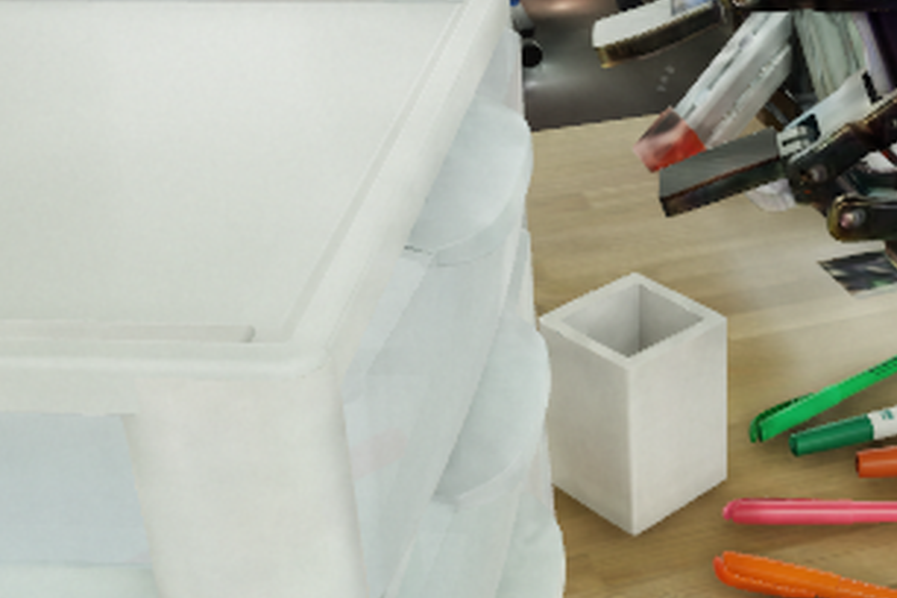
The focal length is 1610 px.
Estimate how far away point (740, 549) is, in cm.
77.2
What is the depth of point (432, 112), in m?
0.476
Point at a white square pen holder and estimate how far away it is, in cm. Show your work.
Pixel: (617, 423)
Edges: (627, 275), (648, 527)
Span in the image = sqrt((648 - 627)**2 + (527 - 275)**2) = 253 px
Physical span ~ 12.5 cm
Depth = focal length * physical span / span in the image = 1610 * 12.5 / 253 = 79.5 cm
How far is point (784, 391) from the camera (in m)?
0.894
